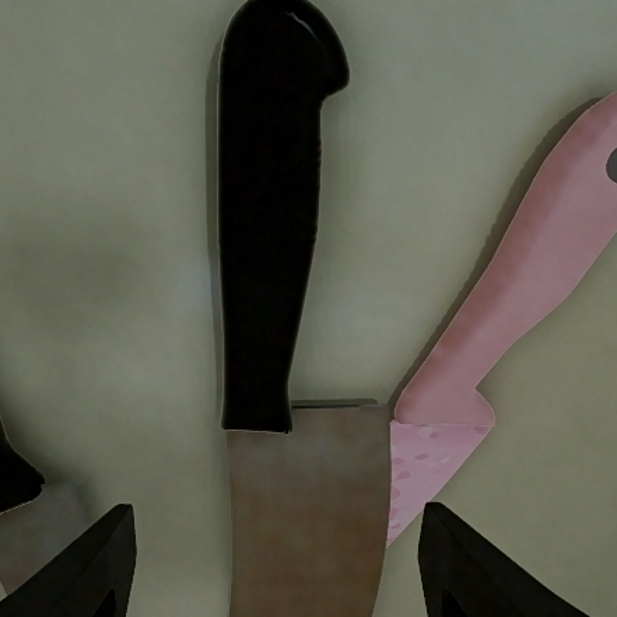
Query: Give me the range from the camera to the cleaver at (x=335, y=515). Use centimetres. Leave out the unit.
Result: 21.4
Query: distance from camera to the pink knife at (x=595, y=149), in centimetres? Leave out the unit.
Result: 14.8
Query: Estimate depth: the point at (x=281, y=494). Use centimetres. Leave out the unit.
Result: 20.8
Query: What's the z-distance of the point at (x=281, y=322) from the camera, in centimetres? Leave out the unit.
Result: 16.5
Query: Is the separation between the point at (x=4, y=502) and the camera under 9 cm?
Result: nope
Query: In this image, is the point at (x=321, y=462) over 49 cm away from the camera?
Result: nope
